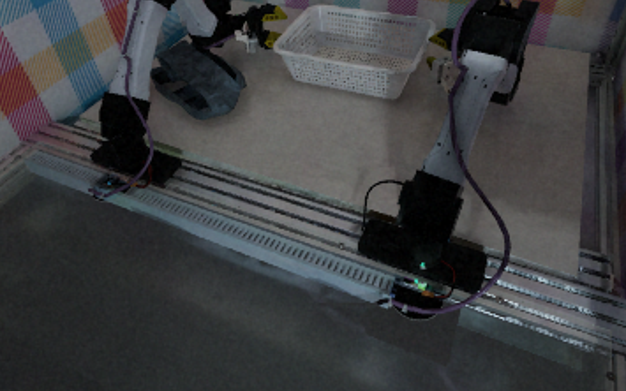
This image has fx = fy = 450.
The 3D distance between the spot at pixel (471, 30) and the white plastic basket at (422, 36) comes to 501 millimeters.
Looking at the spot at pixel (381, 59) and the spot at pixel (545, 145), the one further back is the spot at pixel (381, 59).
Along the camera's viewing axis, the white plastic basket at (422, 36) is 1116 millimeters out.
Measured from the camera, the spot at pixel (44, 87) is 1046 millimeters away.
The distance from the spot at pixel (27, 73) to the spot at pixel (44, 87) is 57 millimeters.
From the lens, the spot at pixel (411, 145) is about 952 millimeters away.
The spot at pixel (27, 73) is at a depth of 994 millimeters.
